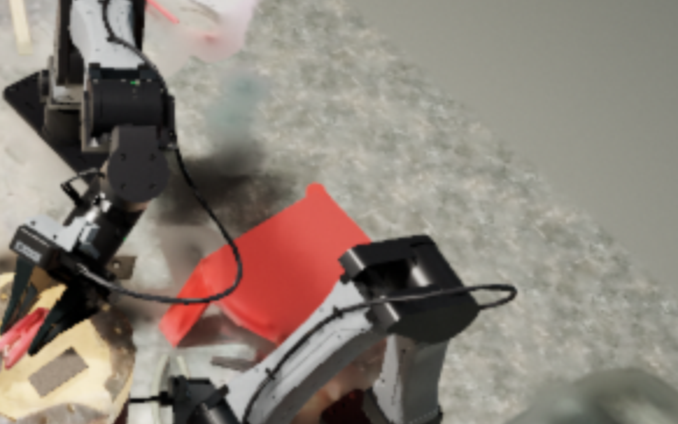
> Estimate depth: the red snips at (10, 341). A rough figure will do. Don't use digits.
One hundred fifty-four centimetres.
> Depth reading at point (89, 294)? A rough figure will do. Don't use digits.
One hundred fifty-three centimetres.
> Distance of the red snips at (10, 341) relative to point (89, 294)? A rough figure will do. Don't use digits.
Nine centimetres.
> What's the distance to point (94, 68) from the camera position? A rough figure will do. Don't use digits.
One hundred sixty-one centimetres.
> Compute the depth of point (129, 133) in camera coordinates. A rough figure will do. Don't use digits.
One hundred fifty centimetres.
